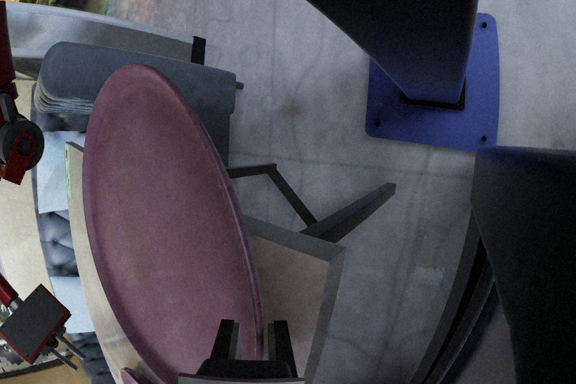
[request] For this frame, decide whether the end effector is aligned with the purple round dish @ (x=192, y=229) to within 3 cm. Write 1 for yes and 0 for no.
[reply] 0
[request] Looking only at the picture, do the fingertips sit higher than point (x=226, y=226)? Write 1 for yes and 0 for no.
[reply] 0.
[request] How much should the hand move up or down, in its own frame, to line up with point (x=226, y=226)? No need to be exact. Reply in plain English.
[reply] Move the gripper 6 cm up.
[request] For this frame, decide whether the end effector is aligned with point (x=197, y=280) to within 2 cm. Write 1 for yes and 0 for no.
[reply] 0
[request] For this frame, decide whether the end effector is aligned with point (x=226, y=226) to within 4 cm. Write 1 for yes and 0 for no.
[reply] 0
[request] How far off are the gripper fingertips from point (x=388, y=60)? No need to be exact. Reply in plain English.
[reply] The gap is 40 cm.
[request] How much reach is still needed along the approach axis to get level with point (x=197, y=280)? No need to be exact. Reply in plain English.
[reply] Still 5 cm.
